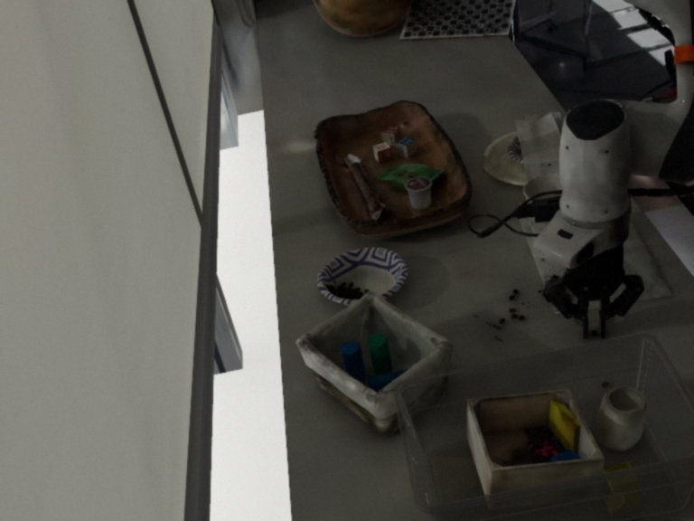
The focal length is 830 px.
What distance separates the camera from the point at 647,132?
1045 millimetres

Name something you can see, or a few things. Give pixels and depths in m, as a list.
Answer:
- patterned bowl [350,265]: 1.425 m
- blue cylinder [353,360]: 1.179 m
- flat yellow block [569,433]: 1.023 m
- brown stick packet [365,181]: 1.611 m

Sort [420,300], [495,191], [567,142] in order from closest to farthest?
1. [567,142]
2. [420,300]
3. [495,191]

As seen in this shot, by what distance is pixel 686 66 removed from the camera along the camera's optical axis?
1018 millimetres

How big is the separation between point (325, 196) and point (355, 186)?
66mm

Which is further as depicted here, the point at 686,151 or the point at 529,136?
the point at 529,136

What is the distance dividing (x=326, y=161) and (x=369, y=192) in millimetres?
155

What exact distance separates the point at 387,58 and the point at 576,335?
3.796ft

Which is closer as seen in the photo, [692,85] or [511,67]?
[692,85]

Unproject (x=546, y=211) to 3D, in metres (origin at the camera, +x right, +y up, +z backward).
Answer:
(0.282, 0.070, -1.174)

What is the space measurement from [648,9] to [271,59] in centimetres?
141.3

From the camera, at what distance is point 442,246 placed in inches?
57.39

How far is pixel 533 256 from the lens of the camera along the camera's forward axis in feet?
4.555

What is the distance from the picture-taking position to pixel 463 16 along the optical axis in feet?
7.366

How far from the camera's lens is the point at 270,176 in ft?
5.785

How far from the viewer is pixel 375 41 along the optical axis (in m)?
2.271

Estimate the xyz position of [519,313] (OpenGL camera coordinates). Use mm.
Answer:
(266, -82, -1283)

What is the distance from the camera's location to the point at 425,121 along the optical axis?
5.746 feet
